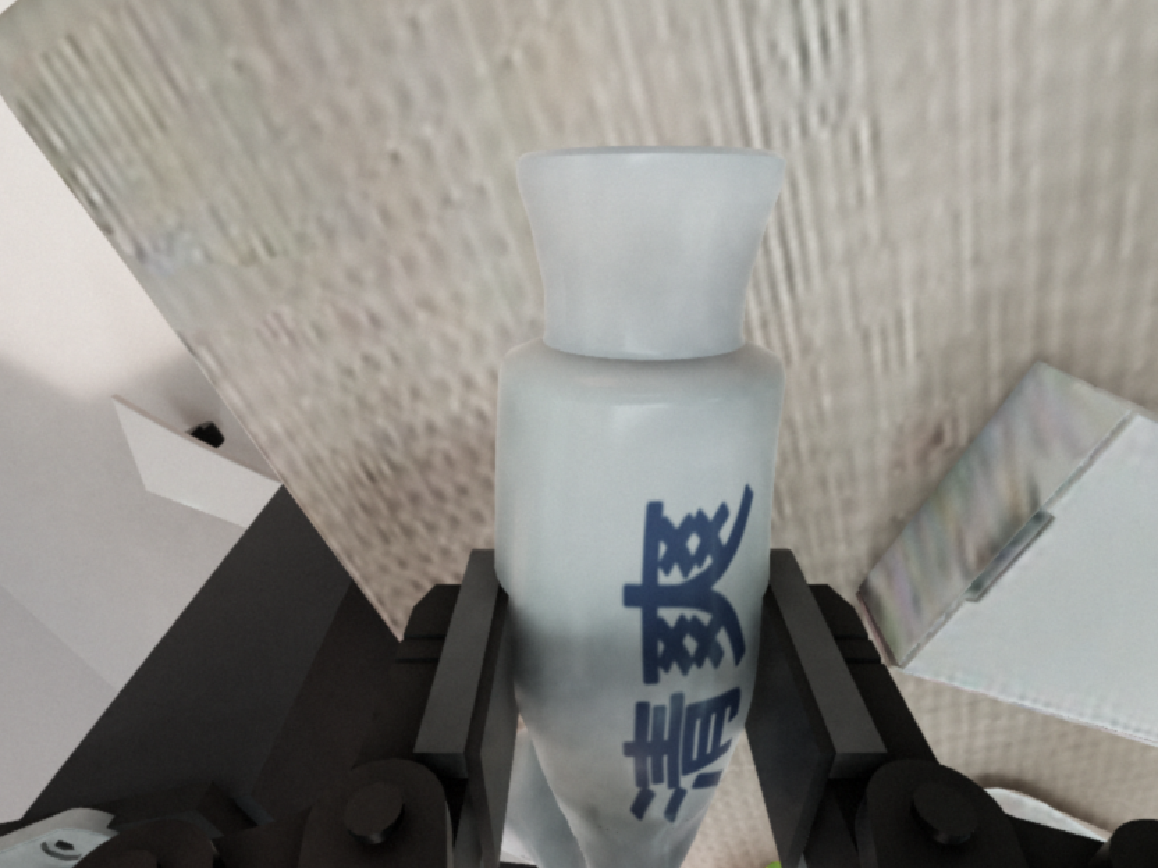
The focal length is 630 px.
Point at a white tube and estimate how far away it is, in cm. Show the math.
Pixel: (627, 614)
Endpoints: (509, 623), (759, 633)
Size in the image = sqrt((759 - 509)^2 + (633 - 623)^2) = 250 px
Physical size ≈ 3.2 cm
Depth = focal length * physical size / size in the image = 630 * 3.2 / 250 = 8.1 cm
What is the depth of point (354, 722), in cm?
39.3
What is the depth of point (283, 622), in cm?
41.1
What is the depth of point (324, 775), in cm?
35.3
